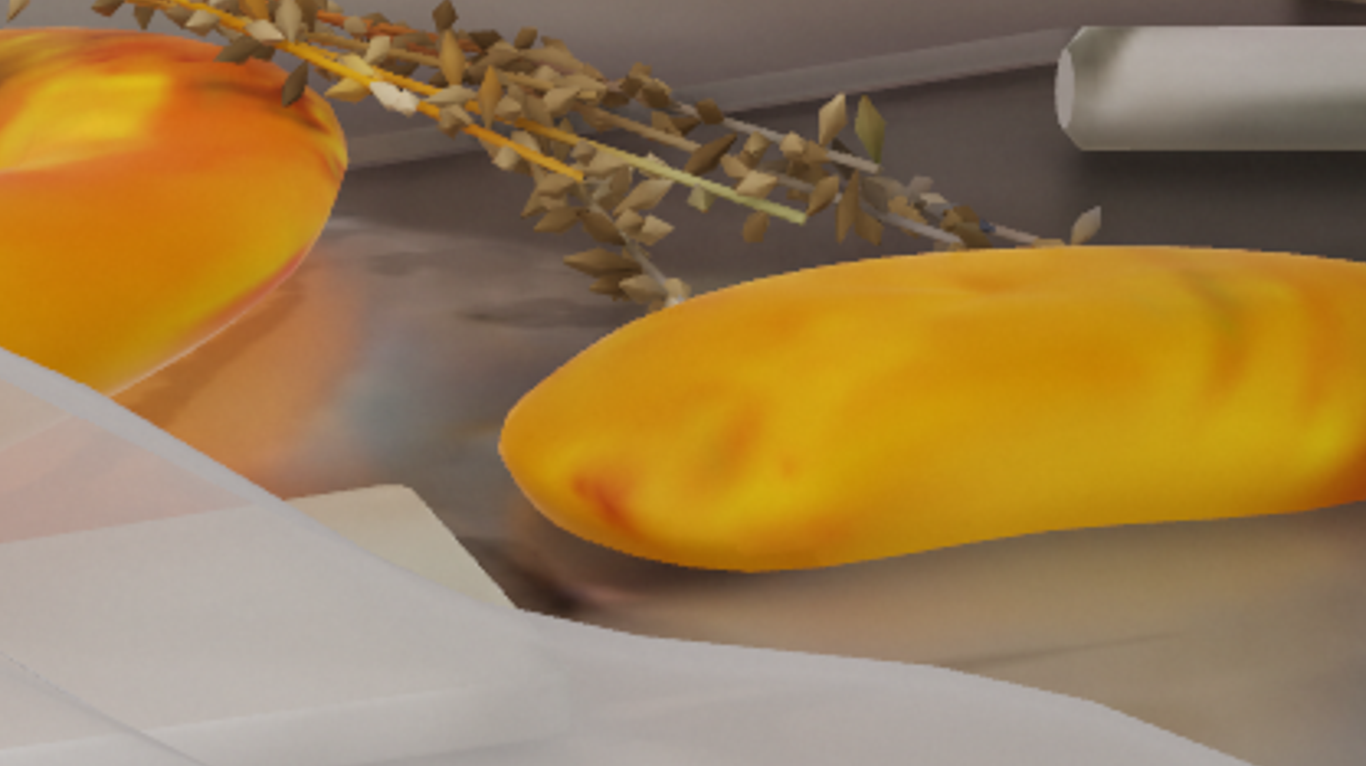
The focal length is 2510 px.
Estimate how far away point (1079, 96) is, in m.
0.531
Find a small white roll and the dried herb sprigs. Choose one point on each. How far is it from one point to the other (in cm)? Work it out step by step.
Small white roll: at (1164, 73), depth ≈ 52.7 cm
Dried herb sprigs: at (234, 4), depth ≈ 48.9 cm
Gap in the image plane ≈ 19.3 cm
Depth gap = 52.7 − 48.9 = 3.8 cm
Straight-line distance = √(gap in the image plane² + depth gap²) = √(19.3² + 3.8²) = 19.7 cm
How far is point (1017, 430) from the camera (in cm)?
33.8
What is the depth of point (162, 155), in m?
0.410
